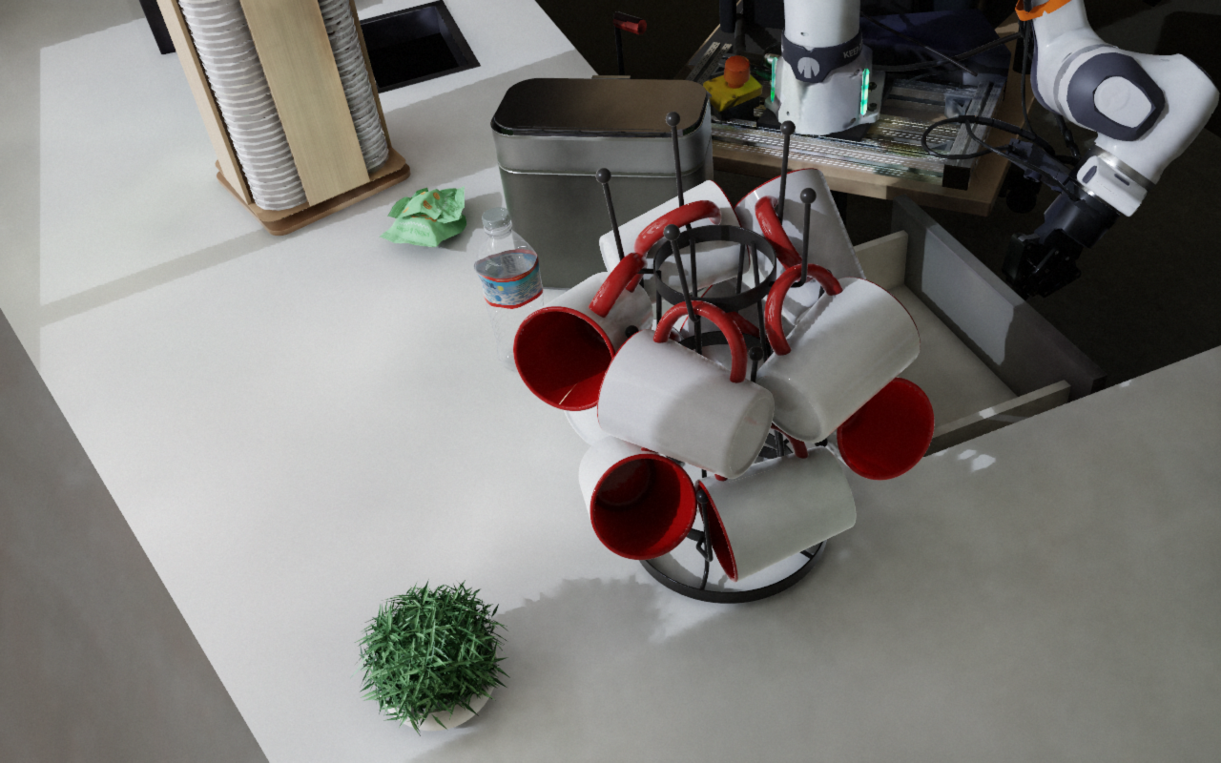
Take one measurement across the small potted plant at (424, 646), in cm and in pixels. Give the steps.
Real size ~ 12.0 cm
Edges: (396, 595), (465, 721)
Size in the image = sqrt((465 - 396)**2 + (721 - 595)**2) = 144 px
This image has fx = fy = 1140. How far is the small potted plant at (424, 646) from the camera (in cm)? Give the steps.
Depth = focal length * real size / size in the image = 1140 * 12.0 / 144 = 95.0 cm
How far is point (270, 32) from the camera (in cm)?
140.2
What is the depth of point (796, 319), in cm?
96.2
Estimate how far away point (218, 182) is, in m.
1.679
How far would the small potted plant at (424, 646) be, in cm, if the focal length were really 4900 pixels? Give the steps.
Depth = focal length * real size / size in the image = 4900 * 12.0 / 144 = 408.3 cm
